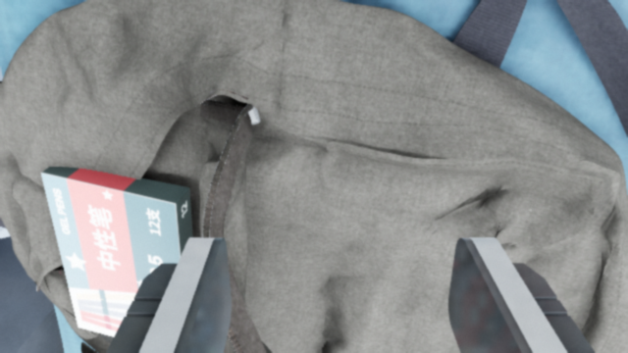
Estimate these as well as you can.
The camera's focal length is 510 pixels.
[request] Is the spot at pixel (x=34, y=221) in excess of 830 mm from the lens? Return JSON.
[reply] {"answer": false}
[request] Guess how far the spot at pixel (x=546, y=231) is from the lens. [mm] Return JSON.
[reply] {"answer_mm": 290}
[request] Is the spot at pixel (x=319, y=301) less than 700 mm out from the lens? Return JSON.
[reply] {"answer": true}
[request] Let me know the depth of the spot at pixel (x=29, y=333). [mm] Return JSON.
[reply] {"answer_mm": 570}
